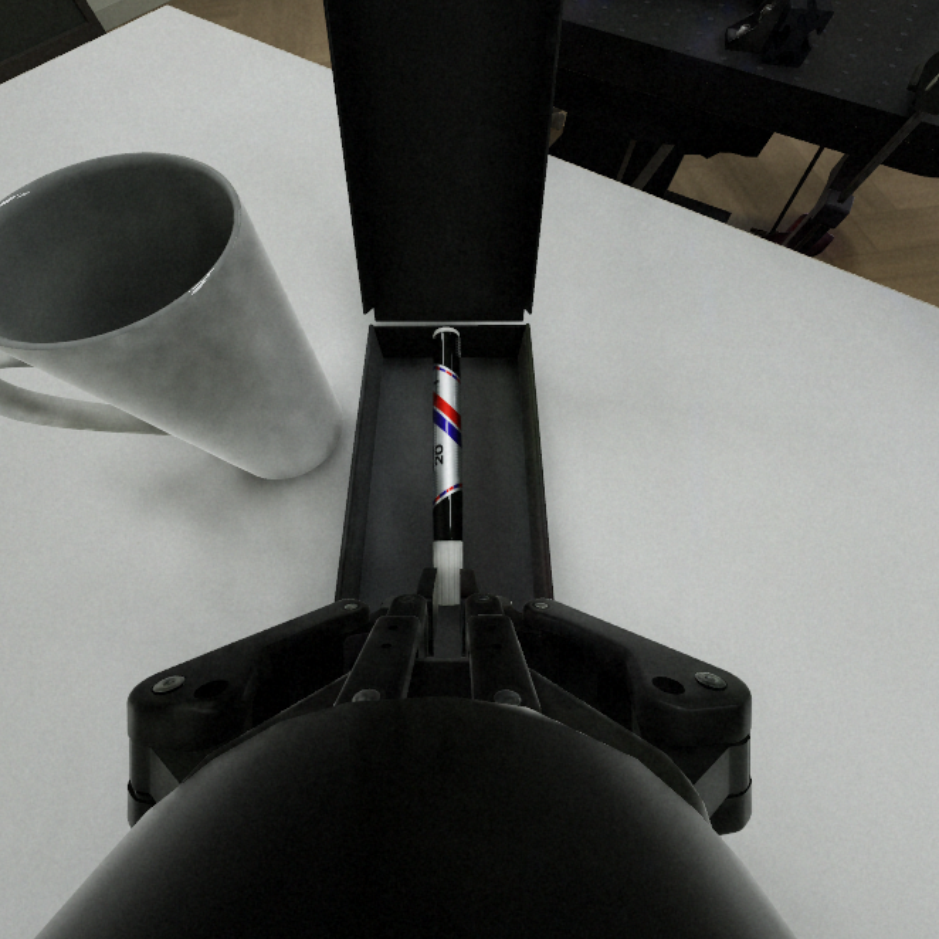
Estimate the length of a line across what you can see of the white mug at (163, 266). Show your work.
Real size ≈ 12.2 cm
Opposite edges: (124, 433), (189, 157)
Apparent size = √((189 - 124)² + (433 - 157)²) = 284 px
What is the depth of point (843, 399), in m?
0.229
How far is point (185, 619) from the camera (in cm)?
18.5
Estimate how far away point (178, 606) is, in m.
0.188
